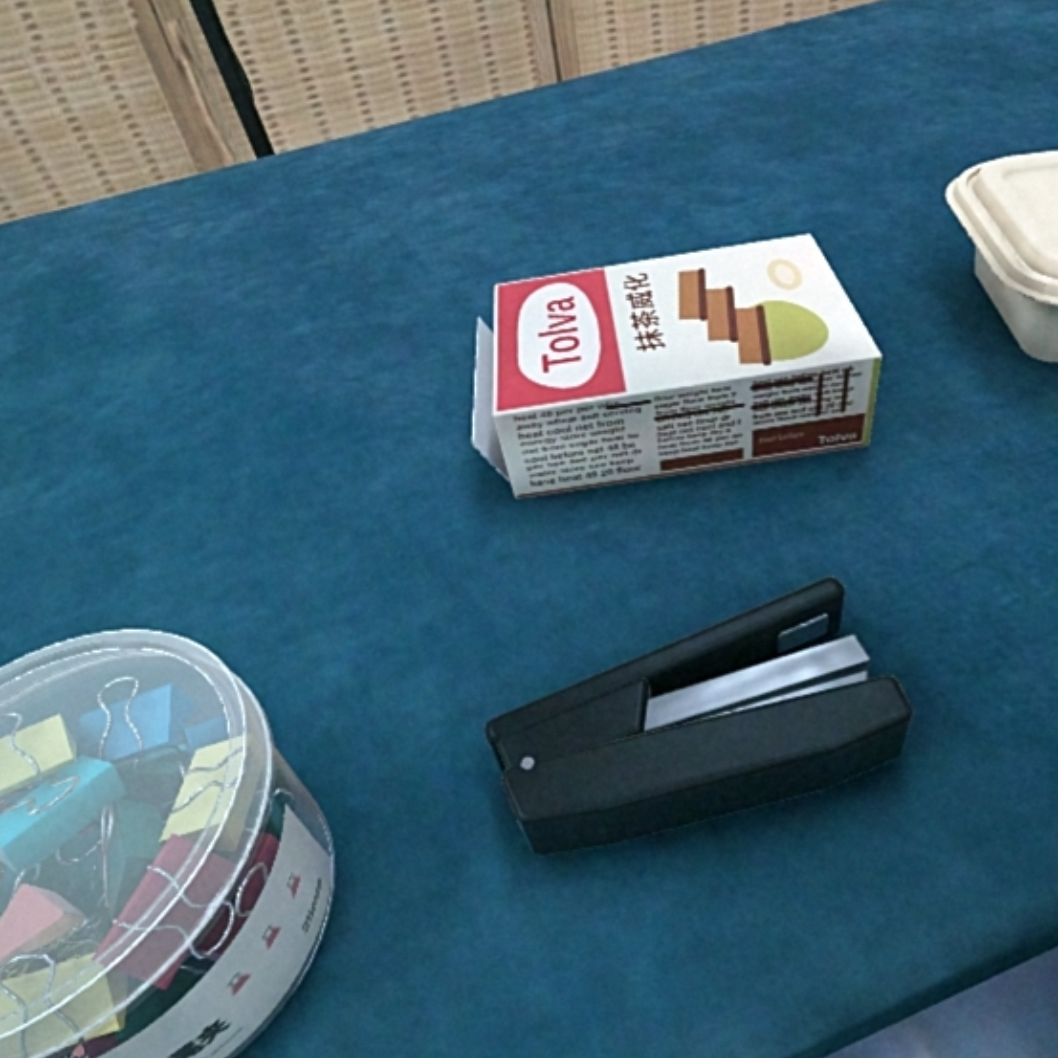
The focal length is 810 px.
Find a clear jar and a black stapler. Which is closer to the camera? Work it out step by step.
Clear jar: pixel (255, 976), depth: about 20.0 cm
Black stapler: pixel (638, 726), depth: about 23.2 cm
Depths: 20.0 < 23.2
Answer: clear jar
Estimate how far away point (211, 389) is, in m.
0.434
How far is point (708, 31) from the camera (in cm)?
122.3
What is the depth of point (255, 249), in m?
0.550
